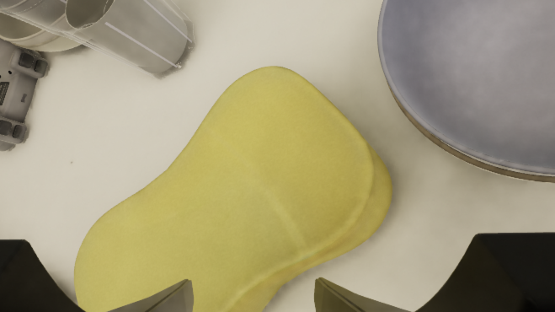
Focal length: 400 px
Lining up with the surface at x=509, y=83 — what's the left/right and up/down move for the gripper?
right 151 mm, then up 36 mm
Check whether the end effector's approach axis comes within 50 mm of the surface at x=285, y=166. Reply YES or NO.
YES
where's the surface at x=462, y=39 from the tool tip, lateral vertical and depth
right 131 mm, then up 54 mm, then forward 141 mm
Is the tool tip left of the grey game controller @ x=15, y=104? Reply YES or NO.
NO
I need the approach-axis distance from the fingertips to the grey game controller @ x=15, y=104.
318 mm
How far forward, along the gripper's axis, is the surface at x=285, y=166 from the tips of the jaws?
91 mm
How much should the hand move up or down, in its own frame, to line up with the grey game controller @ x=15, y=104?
down 79 mm
